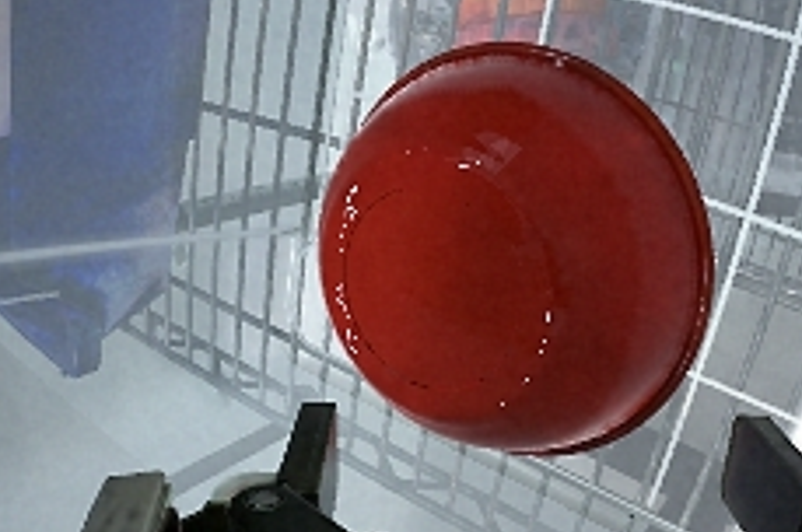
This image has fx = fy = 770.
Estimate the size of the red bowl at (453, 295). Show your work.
Actual span ≈ 14.3 cm
Edge pixels: (516, 42), (516, 454)
Span in pixels = 454 - 42 = 412 px
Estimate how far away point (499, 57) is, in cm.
24.9
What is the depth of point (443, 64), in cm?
26.6
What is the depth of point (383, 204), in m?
0.24
